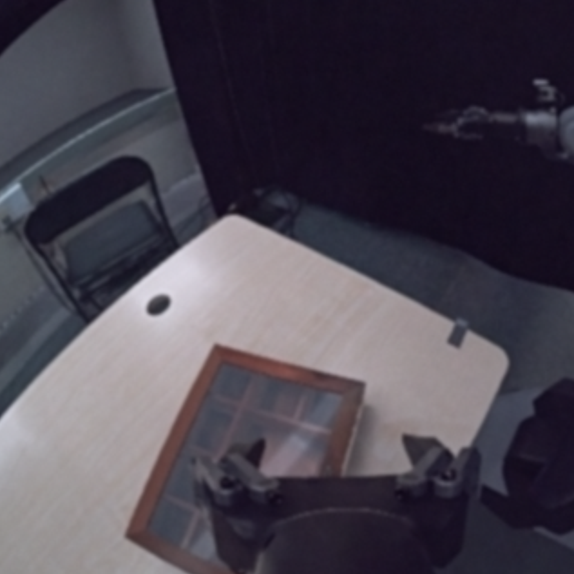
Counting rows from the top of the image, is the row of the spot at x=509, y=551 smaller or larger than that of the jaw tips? larger
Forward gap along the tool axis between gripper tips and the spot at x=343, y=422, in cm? 12.9 centimeters
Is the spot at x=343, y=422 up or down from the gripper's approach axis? down
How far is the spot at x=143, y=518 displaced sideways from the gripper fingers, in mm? 196 millimeters to the left
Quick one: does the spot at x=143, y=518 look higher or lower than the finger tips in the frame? lower
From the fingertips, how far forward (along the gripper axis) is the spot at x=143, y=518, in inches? 2.6 inches
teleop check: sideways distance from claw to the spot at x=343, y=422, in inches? 0.5 inches to the right
